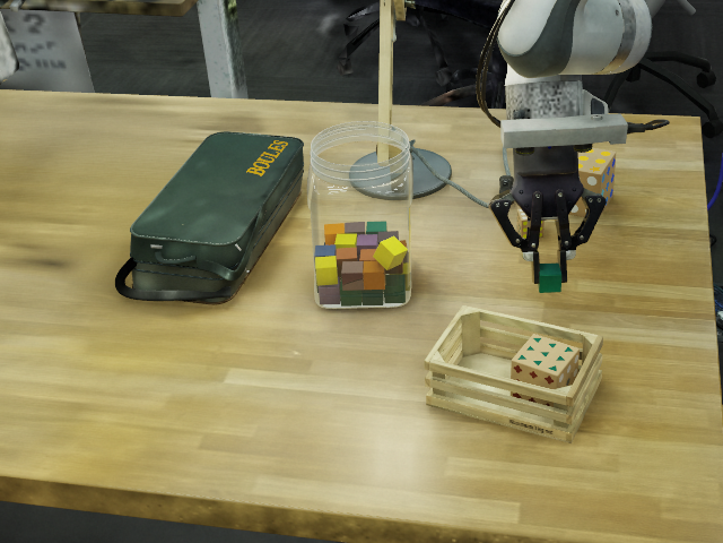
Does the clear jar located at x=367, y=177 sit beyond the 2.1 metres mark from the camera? no
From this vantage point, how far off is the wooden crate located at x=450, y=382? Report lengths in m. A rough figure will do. ~1.2 metres
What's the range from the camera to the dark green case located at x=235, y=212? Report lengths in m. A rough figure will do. ~1.4 metres
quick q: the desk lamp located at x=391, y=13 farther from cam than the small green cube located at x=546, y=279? yes
